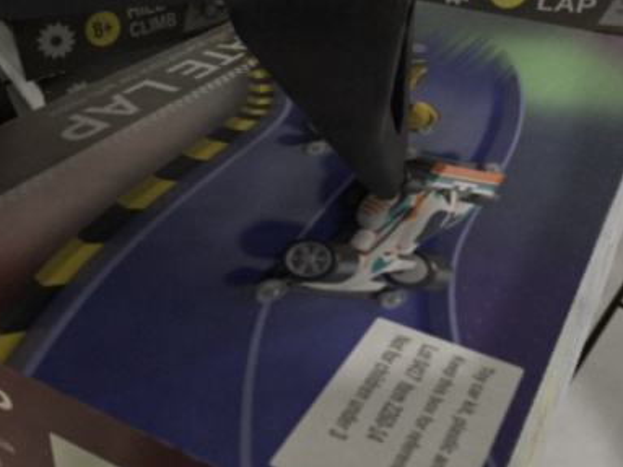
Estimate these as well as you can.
(1) what's the real distance the point at x=508, y=417 to the point at x=155, y=313
Round it. Don't use digits.
Solution: six centimetres
(2) Work out whether the point at x=90, y=80 or the point at x=588, y=139 is the more distant one.
Solution: the point at x=90, y=80
(3) dist the point at x=197, y=186 to the point at x=588, y=139? Round it. Don't use digits.
Solution: ten centimetres
(4) In this picture, how far from the camera is the point at x=230, y=355? Round it. Don't use digits.
Solution: twelve centimetres
(5) Order the point at x=508, y=417 and the point at x=197, y=186 by distance to the camera: which is closest?
Solution: the point at x=508, y=417
